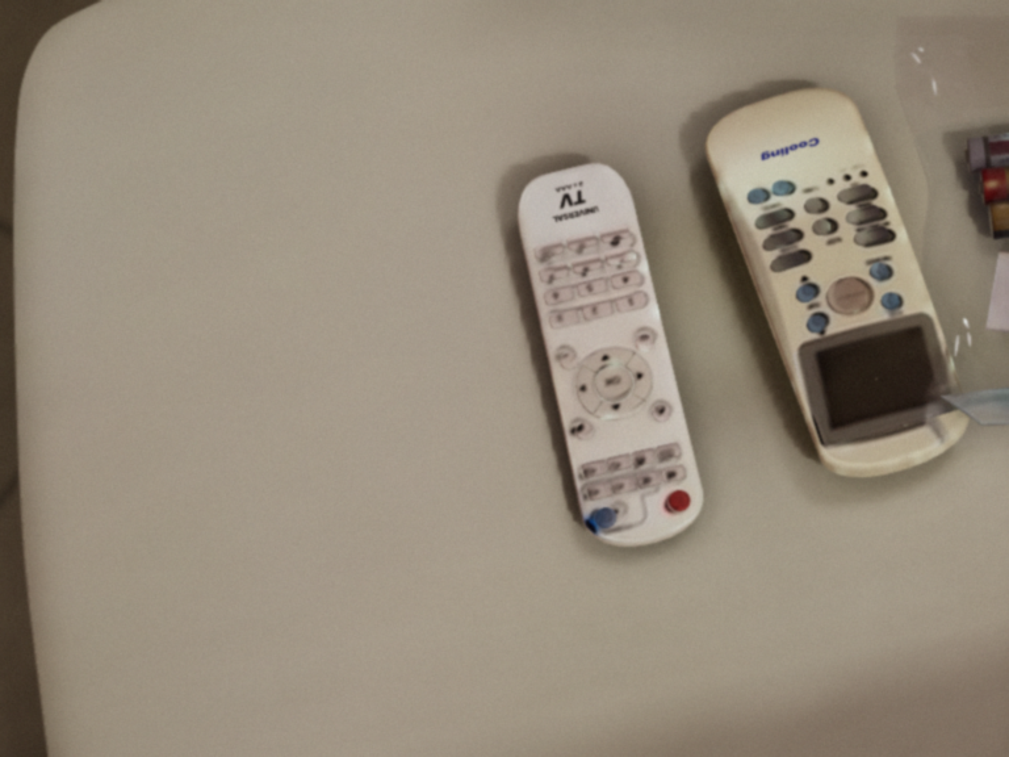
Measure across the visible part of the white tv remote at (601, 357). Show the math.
Actual span ≈ 4.4 cm
Edges: (550, 370), (666, 342)
Apparent span = √((666 − 550)² + (370 − 342)²) = 119 px
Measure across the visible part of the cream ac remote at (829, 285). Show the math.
Actual span ≈ 5.8 cm
Edges: (764, 310), (914, 254)
Apparent span = √((914 − 764)² + (310 − 254)²) = 160 px
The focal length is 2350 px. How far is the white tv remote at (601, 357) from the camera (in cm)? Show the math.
Depth = focal length × actual span / apparent span = 2350 × 4.4 / 119 = 86.9 cm
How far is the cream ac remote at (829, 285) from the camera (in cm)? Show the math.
Depth = focal length × actual span / apparent span = 2350 × 5.8 / 160 = 85.2 cm
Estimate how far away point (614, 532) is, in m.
0.849
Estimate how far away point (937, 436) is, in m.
0.832
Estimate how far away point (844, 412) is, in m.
0.838
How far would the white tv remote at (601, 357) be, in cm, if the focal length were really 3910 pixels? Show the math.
Depth = focal length × actual span / apparent span = 3910 × 4.4 / 119 = 144.6 cm
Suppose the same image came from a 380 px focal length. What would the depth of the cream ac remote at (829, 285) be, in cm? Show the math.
Depth = focal length × actual span / apparent span = 380 × 5.8 / 160 = 13.8 cm
